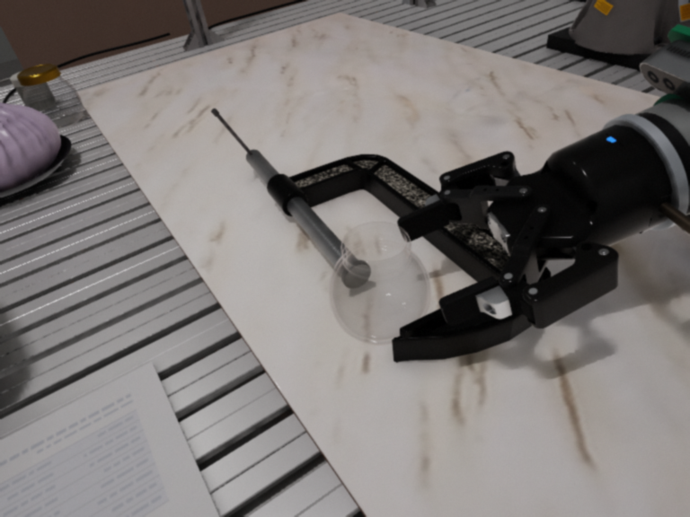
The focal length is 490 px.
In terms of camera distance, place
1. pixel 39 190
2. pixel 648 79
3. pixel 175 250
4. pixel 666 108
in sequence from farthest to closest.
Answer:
pixel 39 190, pixel 175 250, pixel 648 79, pixel 666 108

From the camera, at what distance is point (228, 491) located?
305mm

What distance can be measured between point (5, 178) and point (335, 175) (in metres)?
0.42

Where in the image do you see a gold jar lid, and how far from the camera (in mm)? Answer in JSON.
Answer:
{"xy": [43, 72], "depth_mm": 753}

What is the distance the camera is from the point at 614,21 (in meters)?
0.71

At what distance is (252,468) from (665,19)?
793mm

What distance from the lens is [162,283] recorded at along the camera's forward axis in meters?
0.47

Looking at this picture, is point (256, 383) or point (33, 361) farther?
point (33, 361)

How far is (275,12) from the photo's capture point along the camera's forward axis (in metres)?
1.24

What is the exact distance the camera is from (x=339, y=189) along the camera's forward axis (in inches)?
20.70

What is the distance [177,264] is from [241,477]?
245mm

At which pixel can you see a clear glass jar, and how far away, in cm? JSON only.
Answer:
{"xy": [375, 279], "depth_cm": 32.8}

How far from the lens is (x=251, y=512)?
1.004 ft

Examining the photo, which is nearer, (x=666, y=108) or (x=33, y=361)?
(x=666, y=108)

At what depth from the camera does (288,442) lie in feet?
1.07

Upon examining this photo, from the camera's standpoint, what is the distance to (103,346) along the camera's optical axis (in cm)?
41.5

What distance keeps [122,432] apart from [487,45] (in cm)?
83.3

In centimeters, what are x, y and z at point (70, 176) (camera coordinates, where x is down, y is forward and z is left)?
(-11.3, 66.8, 37.6)

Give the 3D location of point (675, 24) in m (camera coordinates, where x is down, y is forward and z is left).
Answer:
(-0.329, 0.686, -0.464)
